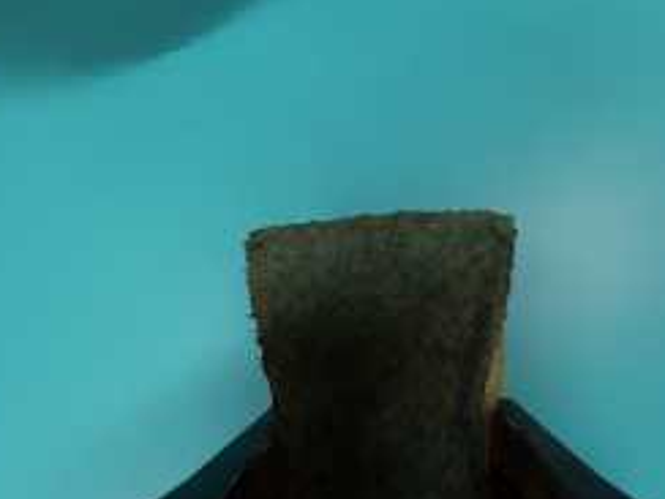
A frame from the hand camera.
**what depth is the surface at column 483, row 377 at
Report lengths in millimeters.**
Somewhere near 85 mm.

**Checking: how far is the surface at column 393, row 6 from my camera right now? Report lengths in millimeters.**
The camera is 144 mm from the surface at column 393, row 6.

**Is the separation between the surface at column 573, row 342 and the camera under 60 mm?**
no

**What distance is the surface at column 72, row 361 from the camera at? Report lengths in millimeters.**
It's about 137 mm away.

